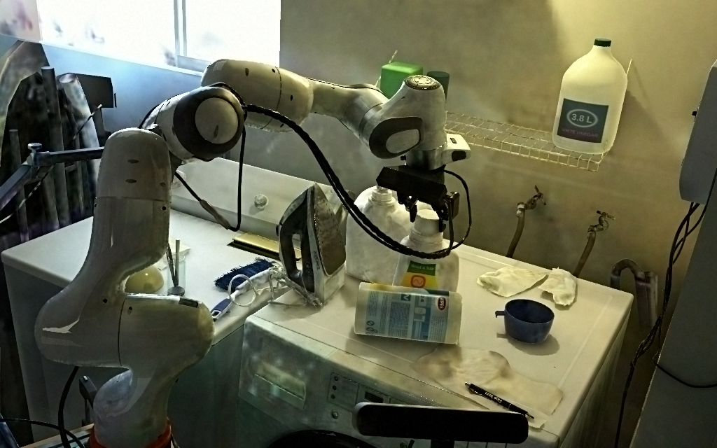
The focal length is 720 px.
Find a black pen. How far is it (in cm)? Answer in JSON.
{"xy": [509, 406], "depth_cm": 131.1}
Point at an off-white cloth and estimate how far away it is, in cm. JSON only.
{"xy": [564, 279], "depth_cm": 175.1}
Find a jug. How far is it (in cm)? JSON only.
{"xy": [594, 108], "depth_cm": 180.6}
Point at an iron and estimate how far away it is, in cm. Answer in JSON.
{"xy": [307, 212], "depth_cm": 159.0}
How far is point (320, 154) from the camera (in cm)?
117.6
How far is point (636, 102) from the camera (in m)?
1.902
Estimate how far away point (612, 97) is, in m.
1.793
